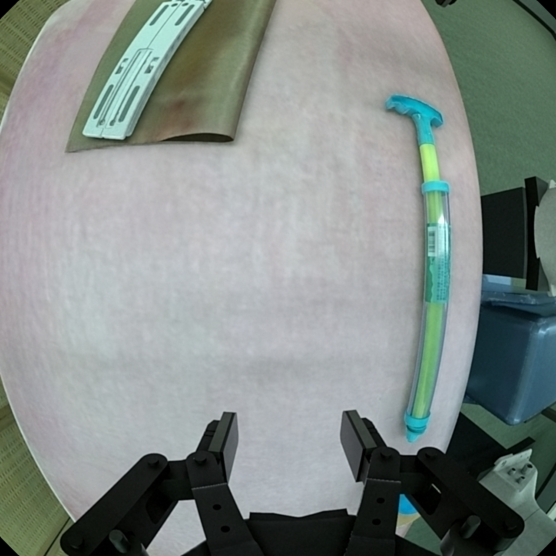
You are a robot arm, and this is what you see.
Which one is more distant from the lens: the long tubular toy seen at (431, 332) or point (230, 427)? the long tubular toy seen at (431, 332)
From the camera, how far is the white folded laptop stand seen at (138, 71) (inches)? about 7.6 inches
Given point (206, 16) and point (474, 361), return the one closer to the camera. point (206, 16)
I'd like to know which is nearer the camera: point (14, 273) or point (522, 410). point (14, 273)
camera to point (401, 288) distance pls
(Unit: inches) about 9.8 inches
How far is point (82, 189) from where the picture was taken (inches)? about 8.7 inches
